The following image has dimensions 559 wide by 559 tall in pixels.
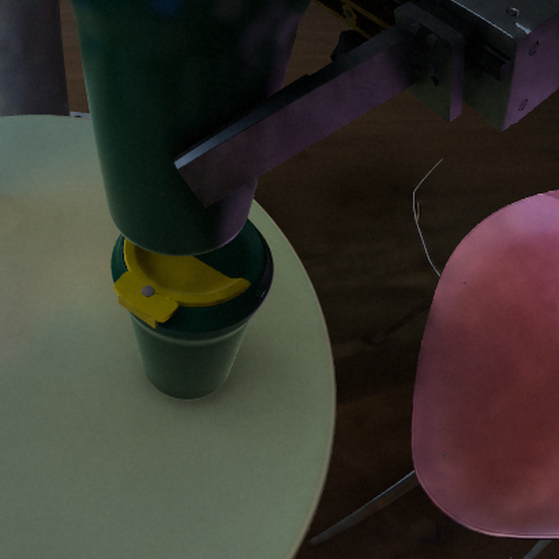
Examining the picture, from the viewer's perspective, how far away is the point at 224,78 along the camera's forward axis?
12.5 centimetres

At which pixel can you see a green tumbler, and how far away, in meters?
(191,372), 0.281 meters

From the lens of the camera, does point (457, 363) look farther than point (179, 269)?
Yes

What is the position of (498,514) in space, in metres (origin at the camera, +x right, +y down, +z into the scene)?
(0.277, 0.305, 0.501)

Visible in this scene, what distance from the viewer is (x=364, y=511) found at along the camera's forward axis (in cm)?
72.6

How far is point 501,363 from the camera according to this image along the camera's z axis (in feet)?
2.411

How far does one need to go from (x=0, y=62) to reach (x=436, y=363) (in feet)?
3.056

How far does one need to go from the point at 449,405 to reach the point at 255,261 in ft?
1.814

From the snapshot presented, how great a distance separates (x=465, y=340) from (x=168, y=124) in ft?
2.408

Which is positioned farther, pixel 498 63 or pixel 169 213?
pixel 169 213

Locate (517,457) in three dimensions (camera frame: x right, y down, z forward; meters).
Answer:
(0.359, 0.280, 0.617)

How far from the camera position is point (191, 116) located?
13.3cm

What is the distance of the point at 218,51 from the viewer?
0.116m

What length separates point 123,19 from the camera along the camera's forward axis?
103 millimetres

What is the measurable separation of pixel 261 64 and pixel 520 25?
82 mm

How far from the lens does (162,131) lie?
0.450ft

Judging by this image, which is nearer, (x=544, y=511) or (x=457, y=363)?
(x=544, y=511)

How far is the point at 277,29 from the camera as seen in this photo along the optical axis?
0.120 m
